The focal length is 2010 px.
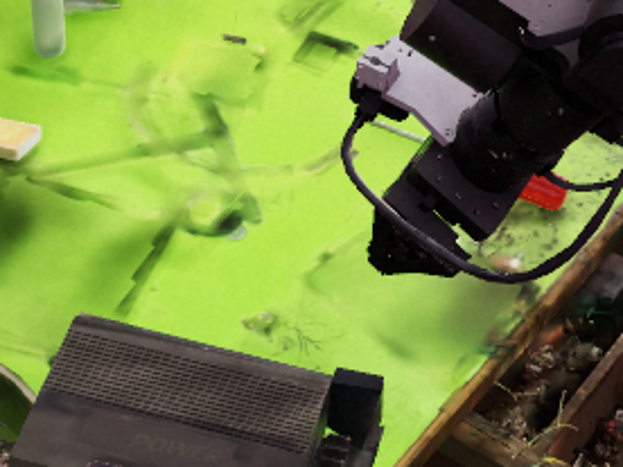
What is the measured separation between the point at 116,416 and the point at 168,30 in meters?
0.65

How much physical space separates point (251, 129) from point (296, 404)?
1.671ft

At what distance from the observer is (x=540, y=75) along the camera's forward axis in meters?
1.17

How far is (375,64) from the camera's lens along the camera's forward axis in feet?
4.06

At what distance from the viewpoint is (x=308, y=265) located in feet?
5.63

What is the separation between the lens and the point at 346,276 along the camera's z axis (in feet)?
5.61

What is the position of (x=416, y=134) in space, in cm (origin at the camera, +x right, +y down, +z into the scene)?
(9.6, -9.0, 183.5)

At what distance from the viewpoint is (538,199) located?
176.0 cm

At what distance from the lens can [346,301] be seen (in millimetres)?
1689

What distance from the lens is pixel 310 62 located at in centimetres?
189.6

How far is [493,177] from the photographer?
1.24 m

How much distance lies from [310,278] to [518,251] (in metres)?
0.18

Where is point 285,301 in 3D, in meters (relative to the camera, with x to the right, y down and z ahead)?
(-0.022, 0.057, 1.686)

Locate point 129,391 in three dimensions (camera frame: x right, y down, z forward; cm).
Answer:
(-12.4, 10.7, 136.6)

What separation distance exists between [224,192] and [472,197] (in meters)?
0.56

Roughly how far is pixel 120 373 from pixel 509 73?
37.0cm

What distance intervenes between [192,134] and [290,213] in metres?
0.13

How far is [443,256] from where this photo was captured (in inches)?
46.29
